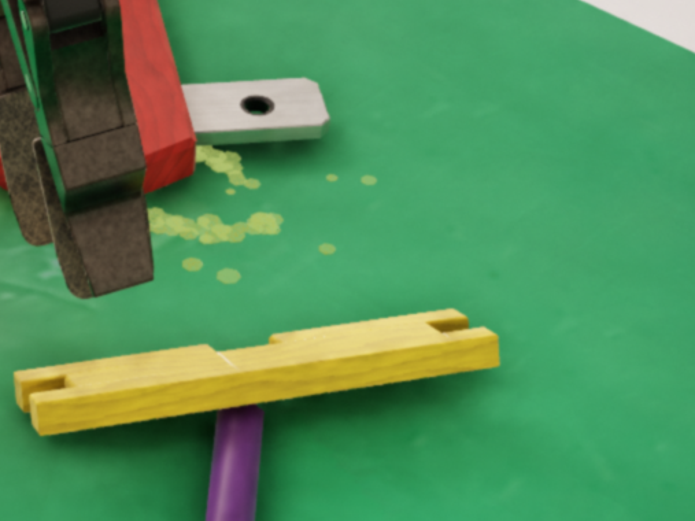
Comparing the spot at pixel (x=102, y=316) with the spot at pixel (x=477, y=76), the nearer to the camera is the spot at pixel (x=102, y=316).
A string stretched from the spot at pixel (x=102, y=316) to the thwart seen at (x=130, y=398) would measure 55 mm.
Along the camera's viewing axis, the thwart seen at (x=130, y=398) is 533 mm out.
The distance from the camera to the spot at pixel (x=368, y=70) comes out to 676 mm.
